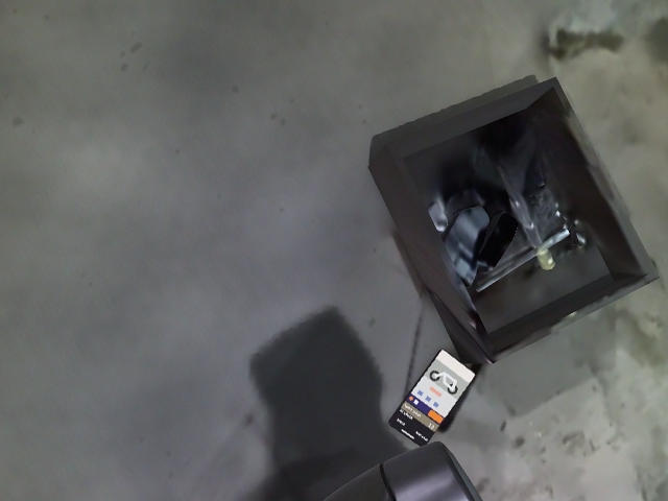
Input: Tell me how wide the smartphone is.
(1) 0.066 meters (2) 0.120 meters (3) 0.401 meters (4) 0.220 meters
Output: (1) 0.066 meters
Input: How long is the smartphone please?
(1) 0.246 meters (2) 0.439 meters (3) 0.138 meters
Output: (3) 0.138 meters
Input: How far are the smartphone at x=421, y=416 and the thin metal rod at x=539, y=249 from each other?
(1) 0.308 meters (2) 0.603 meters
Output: (1) 0.308 meters
